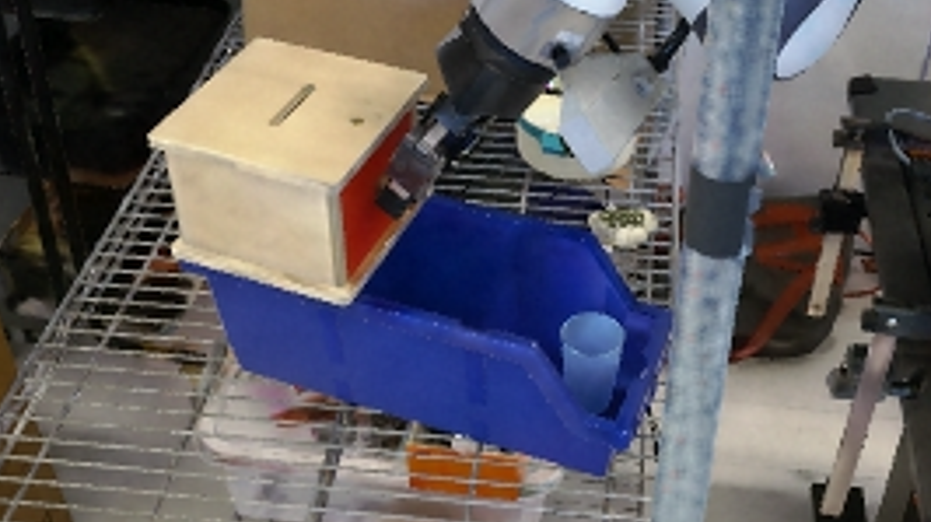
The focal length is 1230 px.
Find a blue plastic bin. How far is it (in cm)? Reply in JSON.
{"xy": [407, 334], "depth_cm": 89.1}
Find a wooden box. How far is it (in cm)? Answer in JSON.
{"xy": [236, 141], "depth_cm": 84.6}
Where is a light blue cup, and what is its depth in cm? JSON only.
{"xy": [582, 348], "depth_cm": 97.7}
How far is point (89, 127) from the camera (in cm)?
173.8
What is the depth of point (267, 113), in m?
0.874
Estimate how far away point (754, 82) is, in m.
0.438
